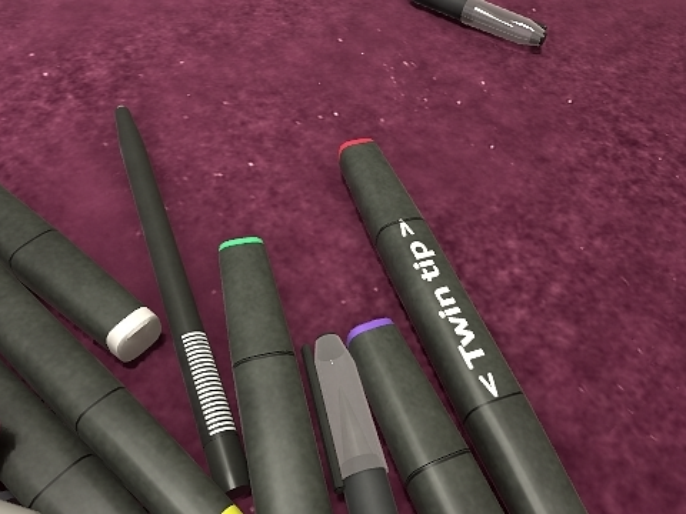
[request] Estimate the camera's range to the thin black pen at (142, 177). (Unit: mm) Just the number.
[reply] 185
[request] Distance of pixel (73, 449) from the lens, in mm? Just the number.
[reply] 128
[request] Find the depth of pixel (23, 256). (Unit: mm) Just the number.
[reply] 158
